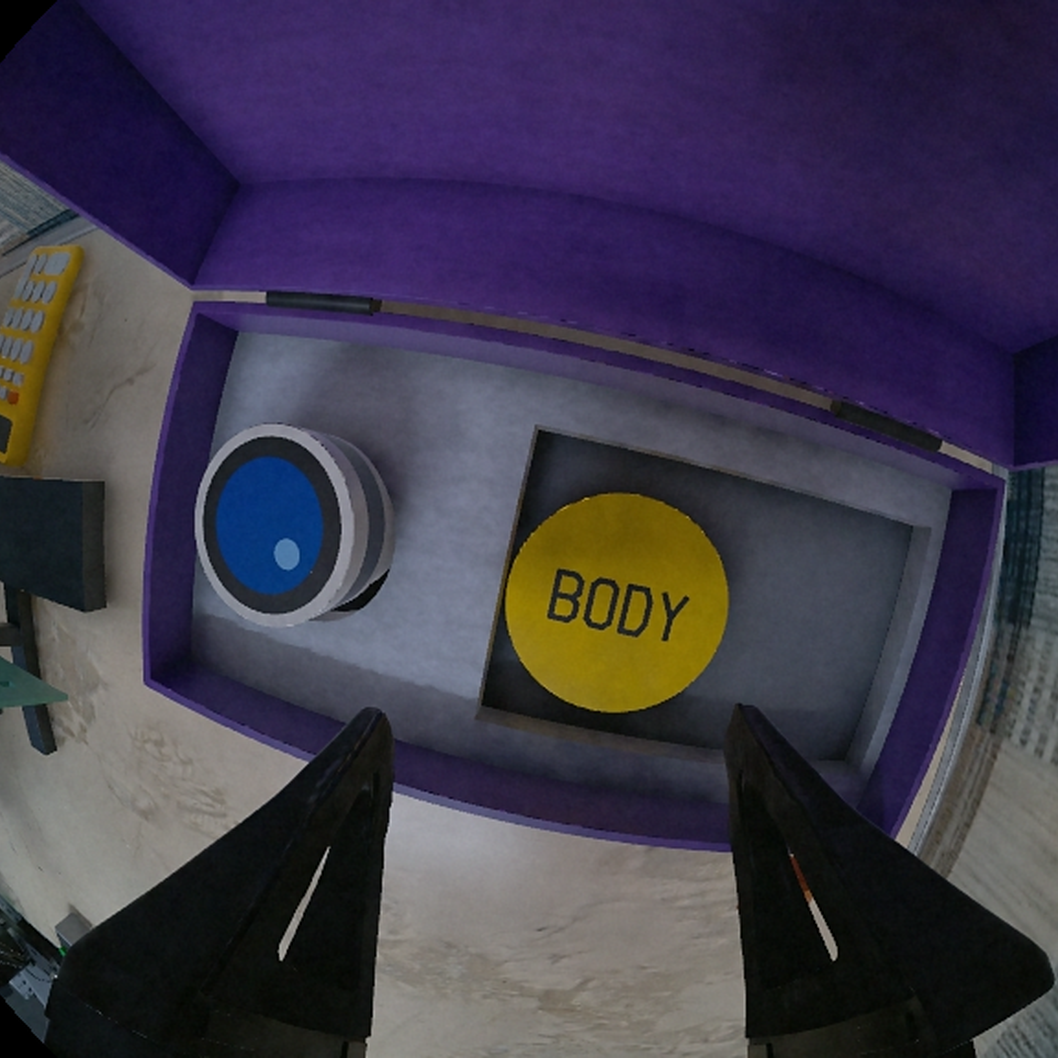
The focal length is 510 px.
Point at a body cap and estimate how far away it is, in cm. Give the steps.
Pixel: (636, 562)
Edges: (505, 603), (729, 603)
Apparent size = 729 - 505 = 224 px
Physical size: about 6.4 cm
Distance from the camera = focal length * physical size / apparent size = 510 * 6.4 / 224 = 14.6 cm
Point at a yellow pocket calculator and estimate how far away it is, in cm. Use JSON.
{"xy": [19, 408], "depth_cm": 16.5}
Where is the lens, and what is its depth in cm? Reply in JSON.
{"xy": [320, 500], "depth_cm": 11.6}
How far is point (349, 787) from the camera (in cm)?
7.5
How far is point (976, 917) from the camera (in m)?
0.04
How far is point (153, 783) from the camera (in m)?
0.19
